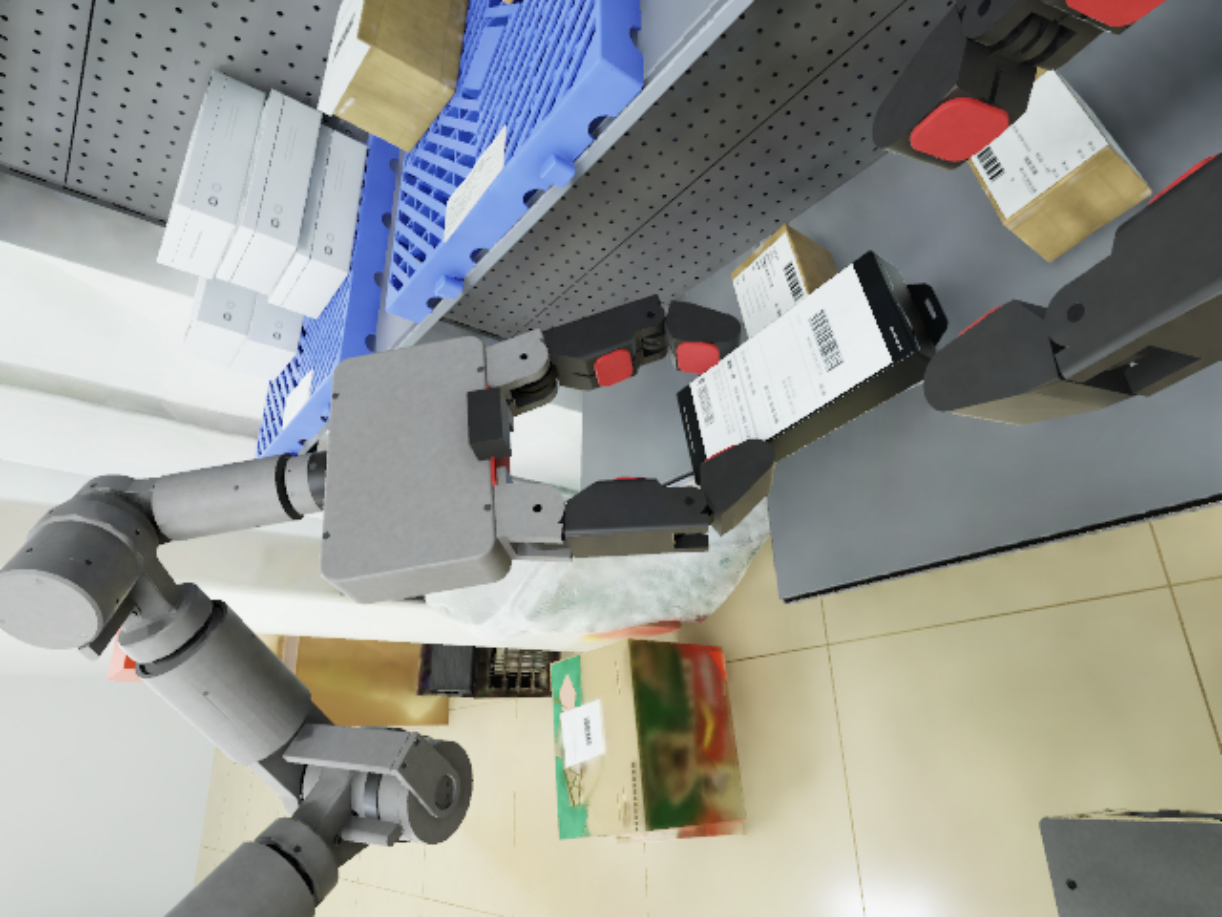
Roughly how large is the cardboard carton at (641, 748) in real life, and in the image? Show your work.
True size ~ 35.8 cm
Endpoints: (628, 638), (652, 830)
Size in pixels = sqrt((652 - 628)**2 + (830 - 638)**2) = 193 px
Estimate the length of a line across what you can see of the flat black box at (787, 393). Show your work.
True size ~ 19.0 cm
Endpoints: (691, 464), (932, 288)
Size in pixels = sqrt((932 - 691)**2 + (464 - 288)**2) = 298 px
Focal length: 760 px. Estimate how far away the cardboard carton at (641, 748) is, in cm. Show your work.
Depth = focal length * true size / size in pixels = 760 * 35.8 / 193 = 141.0 cm
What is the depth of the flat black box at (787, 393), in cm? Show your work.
Depth = focal length * true size / size in pixels = 760 * 19.0 / 298 = 48.5 cm
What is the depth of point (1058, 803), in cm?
114.9
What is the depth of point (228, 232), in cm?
71.5
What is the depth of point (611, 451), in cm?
118.2
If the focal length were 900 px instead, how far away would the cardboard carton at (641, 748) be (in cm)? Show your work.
Depth = focal length * true size / size in pixels = 900 * 35.8 / 193 = 166.9 cm
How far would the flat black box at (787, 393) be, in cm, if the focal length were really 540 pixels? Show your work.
Depth = focal length * true size / size in pixels = 540 * 19.0 / 298 = 34.4 cm
